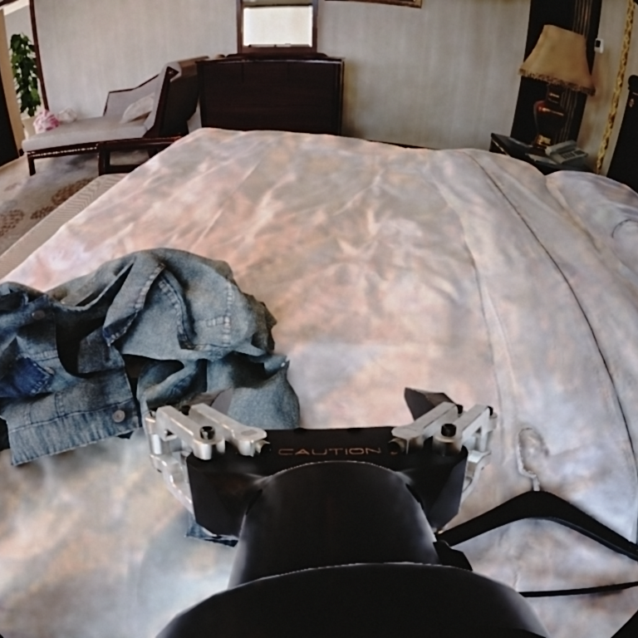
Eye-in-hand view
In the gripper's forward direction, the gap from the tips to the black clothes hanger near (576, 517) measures 0.09 meters.
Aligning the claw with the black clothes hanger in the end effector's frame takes 0.33 meters to the right and 0.21 meters down.
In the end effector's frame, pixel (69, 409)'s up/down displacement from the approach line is 0.10 meters down.
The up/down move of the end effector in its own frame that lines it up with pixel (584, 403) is 0.10 meters down.
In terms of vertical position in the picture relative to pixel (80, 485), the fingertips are further up.
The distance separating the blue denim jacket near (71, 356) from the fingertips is 0.45 meters.
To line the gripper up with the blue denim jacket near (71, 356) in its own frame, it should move 0.35 meters to the left and 0.05 meters down.
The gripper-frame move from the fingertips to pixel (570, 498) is 0.33 meters to the right, 0.20 meters down and 0.12 meters forward.
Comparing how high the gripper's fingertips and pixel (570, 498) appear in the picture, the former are higher.
